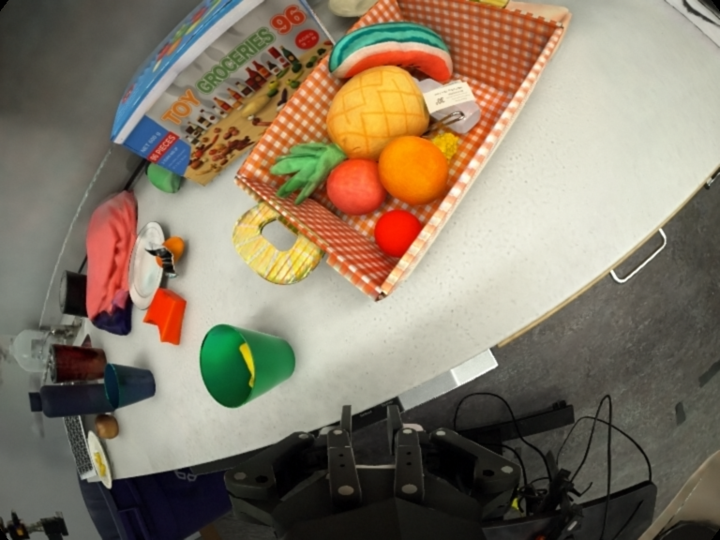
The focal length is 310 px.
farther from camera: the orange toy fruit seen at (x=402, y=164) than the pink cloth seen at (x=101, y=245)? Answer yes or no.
No
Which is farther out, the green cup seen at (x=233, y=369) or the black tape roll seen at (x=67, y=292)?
The black tape roll
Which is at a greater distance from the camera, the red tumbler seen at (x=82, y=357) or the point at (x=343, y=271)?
The red tumbler seen at (x=82, y=357)
